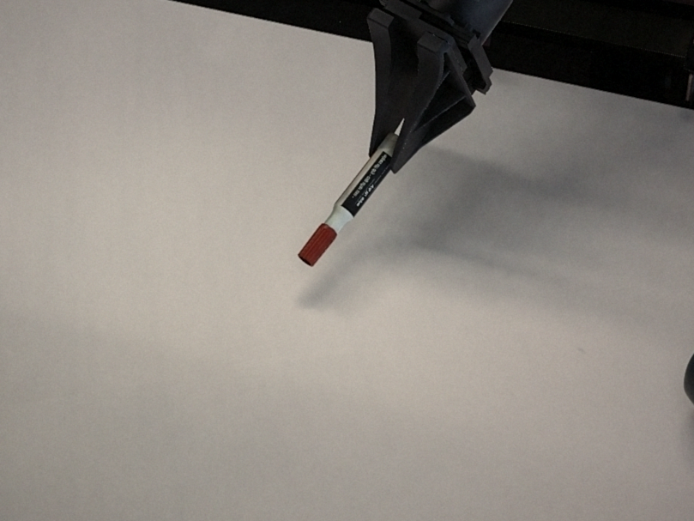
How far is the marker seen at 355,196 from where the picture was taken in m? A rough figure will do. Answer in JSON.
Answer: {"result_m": 1.3}
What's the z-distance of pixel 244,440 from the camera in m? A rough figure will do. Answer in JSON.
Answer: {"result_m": 1.2}
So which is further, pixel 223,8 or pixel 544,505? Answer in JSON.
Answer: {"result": "pixel 223,8"}
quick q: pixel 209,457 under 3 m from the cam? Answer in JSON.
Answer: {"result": true}
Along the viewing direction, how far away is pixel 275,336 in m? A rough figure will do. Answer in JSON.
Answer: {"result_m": 1.3}
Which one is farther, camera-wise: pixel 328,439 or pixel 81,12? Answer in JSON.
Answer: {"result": "pixel 81,12"}
